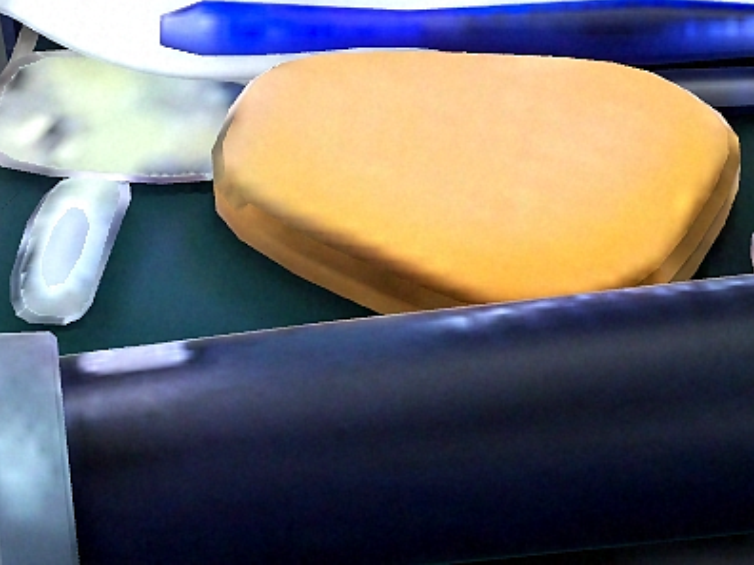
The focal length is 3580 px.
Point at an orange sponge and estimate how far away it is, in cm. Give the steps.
Position in the image: (419, 231)
Opposite edges: (213, 183), (738, 183)
Apparent size = 738 - 213 = 525 px
Real size ≈ 8.4 cm
Distance from the camera = focal length * real size / apparent size = 3580 * 8.4 / 525 = 57.3 cm
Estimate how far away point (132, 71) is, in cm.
60.5
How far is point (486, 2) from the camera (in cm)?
60.7
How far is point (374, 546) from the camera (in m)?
0.510
